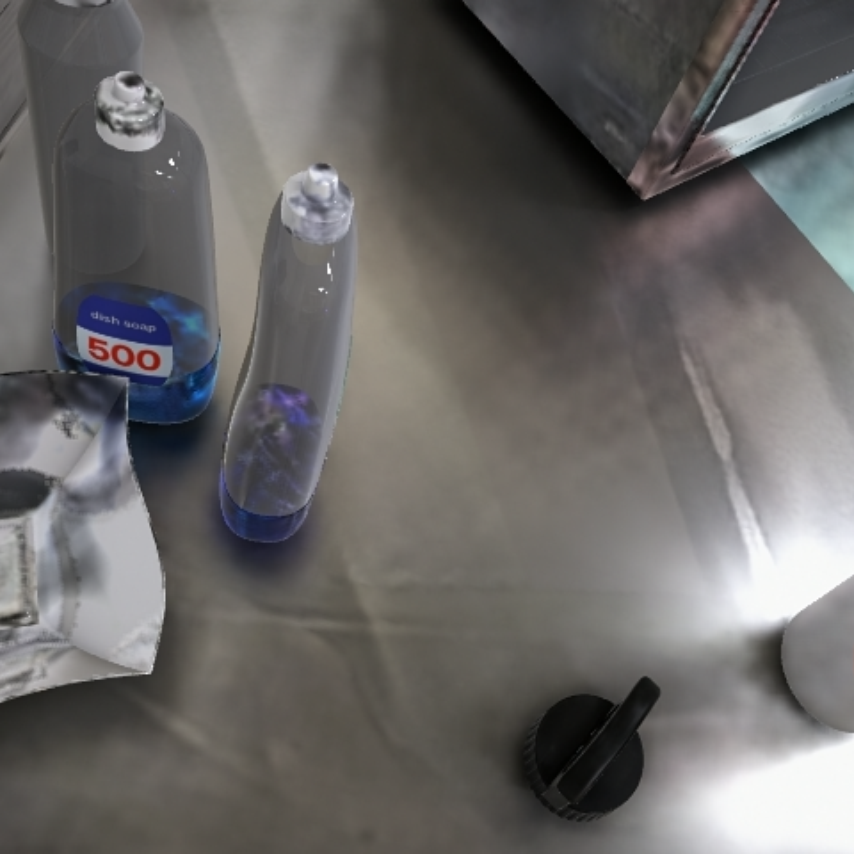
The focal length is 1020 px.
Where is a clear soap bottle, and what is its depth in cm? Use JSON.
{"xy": [157, 225], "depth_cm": 47.4}
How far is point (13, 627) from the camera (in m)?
0.541
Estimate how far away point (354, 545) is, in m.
0.629
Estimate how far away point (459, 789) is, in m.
0.576
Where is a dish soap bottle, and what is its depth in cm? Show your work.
Position in the image: (298, 395)
Edges: (243, 361), (344, 381)
Size in pixels = sqrt((344 - 243)^2 + (381 - 361)^2) = 103 px
True size ≈ 5.2 cm
Depth = focal length * true size / size in pixels = 1020 * 5.2 / 103 = 51.5 cm
